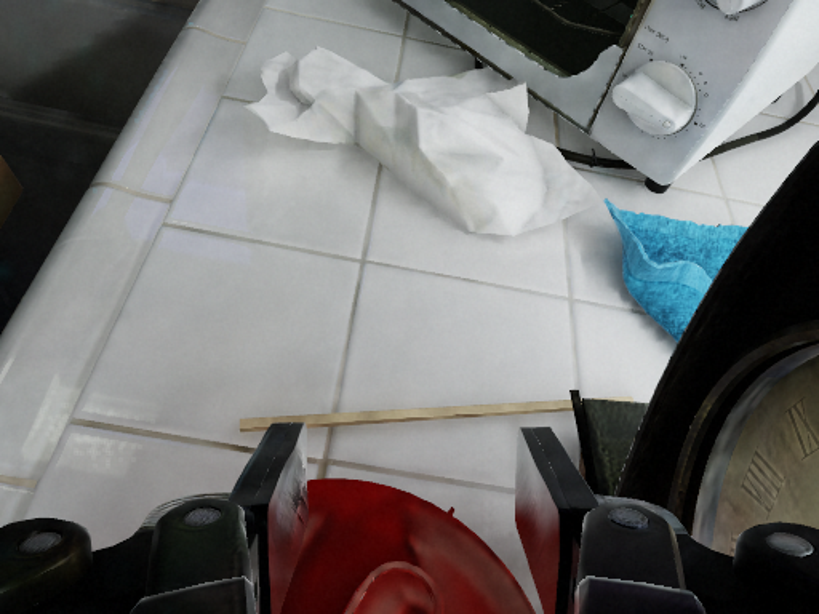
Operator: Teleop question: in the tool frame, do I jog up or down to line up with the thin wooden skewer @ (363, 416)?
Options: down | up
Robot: down
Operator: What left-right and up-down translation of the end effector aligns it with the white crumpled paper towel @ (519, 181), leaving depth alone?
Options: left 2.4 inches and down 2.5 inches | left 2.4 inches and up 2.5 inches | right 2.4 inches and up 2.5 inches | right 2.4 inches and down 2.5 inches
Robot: right 2.4 inches and up 2.5 inches
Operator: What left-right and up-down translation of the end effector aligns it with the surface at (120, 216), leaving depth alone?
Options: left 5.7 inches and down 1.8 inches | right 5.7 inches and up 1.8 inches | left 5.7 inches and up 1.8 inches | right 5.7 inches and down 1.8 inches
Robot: left 5.7 inches and up 1.8 inches
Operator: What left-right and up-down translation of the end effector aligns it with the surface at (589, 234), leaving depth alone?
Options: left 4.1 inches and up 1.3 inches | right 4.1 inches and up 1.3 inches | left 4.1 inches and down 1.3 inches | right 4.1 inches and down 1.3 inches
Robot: right 4.1 inches and up 1.3 inches
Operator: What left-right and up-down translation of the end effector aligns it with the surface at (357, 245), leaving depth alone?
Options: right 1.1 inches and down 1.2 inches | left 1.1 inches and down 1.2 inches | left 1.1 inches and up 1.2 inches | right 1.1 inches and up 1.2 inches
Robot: left 1.1 inches and up 1.2 inches
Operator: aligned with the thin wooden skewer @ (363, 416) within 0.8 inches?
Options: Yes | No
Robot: No
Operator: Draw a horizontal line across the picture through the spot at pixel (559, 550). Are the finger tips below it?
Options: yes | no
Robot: no
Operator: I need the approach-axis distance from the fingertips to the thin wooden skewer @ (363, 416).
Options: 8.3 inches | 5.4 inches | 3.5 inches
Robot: 5.4 inches
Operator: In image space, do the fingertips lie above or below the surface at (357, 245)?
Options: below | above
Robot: below
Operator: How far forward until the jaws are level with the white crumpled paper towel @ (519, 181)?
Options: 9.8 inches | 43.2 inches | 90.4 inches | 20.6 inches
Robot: 9.8 inches
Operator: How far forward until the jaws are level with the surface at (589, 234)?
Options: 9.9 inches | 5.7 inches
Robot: 9.9 inches
